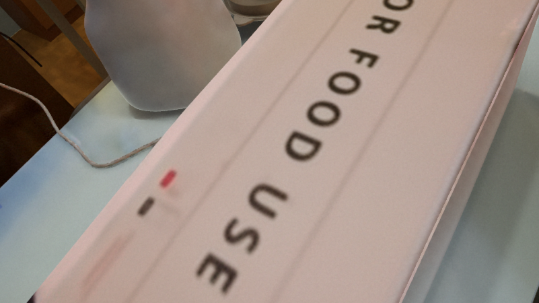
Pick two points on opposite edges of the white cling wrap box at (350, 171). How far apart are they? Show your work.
True size ~ 17.3 cm
Edge pixels: (223, 67), (446, 249)
Size in pixels = sqrt((446 - 223)**2 + (249 - 67)**2) = 288 px
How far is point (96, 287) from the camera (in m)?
0.182
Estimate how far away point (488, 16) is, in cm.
22.2
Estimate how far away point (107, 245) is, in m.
0.193
